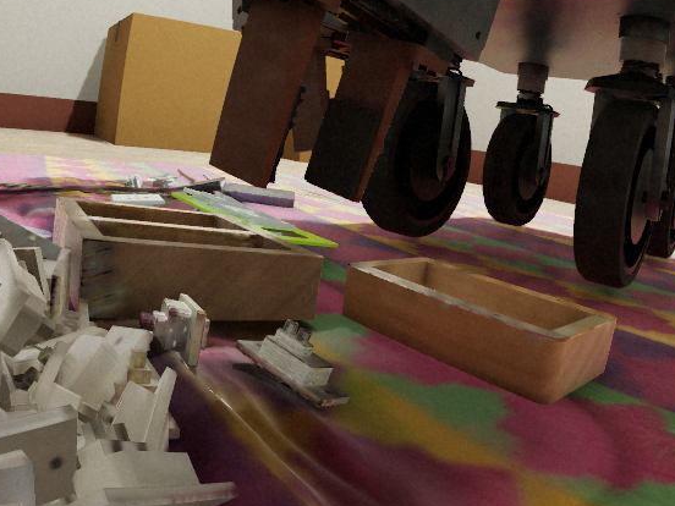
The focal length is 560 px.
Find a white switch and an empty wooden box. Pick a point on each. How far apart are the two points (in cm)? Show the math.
White switch: pixel (180, 319), depth ~ 21.8 cm
Empty wooden box: pixel (577, 341), depth ~ 28.0 cm
Difference across the image ~ 18.6 cm
Depth difference = 28.0 - 21.8 = 6.2 cm
Distance = sqrt(difference across the image**2 + depth difference**2) = sqrt(18.6**2 + 6.2**2) = 19.6 cm
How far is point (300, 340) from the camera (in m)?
0.249
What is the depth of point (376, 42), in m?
0.223
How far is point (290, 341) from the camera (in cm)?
25.0
